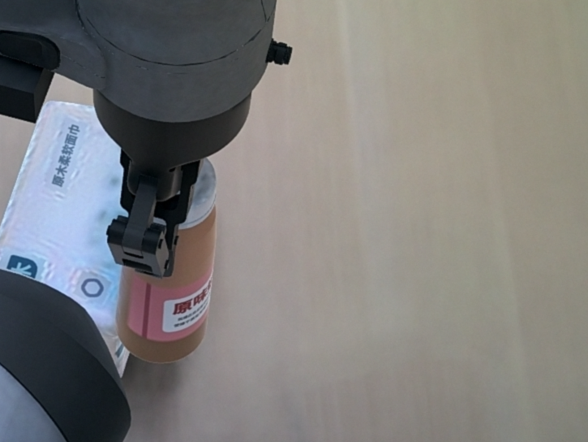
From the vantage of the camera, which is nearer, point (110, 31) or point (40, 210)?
point (110, 31)

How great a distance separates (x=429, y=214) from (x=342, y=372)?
12.8cm

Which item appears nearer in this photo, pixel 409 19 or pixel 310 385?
pixel 310 385

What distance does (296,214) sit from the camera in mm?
1312

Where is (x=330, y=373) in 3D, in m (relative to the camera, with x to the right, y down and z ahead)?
(0.023, 0.095, 1.257)

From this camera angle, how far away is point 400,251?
1.30 meters

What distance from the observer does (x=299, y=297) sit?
1282 millimetres

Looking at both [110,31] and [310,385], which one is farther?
[310,385]

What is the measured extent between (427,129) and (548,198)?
94 millimetres

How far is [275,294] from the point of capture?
128.3 centimetres

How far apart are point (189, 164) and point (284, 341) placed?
1.042 feet

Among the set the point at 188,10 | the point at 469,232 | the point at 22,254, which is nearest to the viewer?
the point at 188,10

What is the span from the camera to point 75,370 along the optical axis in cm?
62.6

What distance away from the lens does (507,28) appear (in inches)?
54.67

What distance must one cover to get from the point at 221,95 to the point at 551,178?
1.604 ft

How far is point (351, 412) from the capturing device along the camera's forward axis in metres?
1.25

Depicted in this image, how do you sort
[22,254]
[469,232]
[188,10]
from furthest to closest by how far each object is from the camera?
[469,232], [22,254], [188,10]

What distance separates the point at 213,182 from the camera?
1021mm

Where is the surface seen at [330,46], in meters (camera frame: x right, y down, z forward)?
(0.025, -0.119, 1.377)

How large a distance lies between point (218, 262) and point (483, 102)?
0.22 m

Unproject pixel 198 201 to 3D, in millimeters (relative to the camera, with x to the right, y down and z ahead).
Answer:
(-48, -10, 1014)

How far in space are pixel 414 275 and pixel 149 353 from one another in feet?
0.77

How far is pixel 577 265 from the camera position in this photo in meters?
1.30
